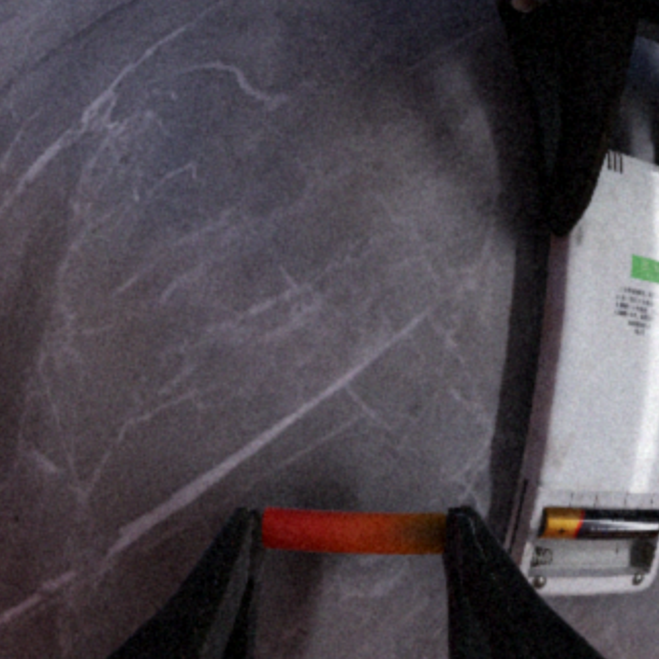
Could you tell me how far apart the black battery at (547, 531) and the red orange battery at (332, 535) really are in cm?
6.3
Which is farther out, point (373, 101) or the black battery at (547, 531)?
point (373, 101)
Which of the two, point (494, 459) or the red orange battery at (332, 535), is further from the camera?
point (494, 459)
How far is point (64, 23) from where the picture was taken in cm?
14.6
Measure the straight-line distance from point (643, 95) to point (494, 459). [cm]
14.5
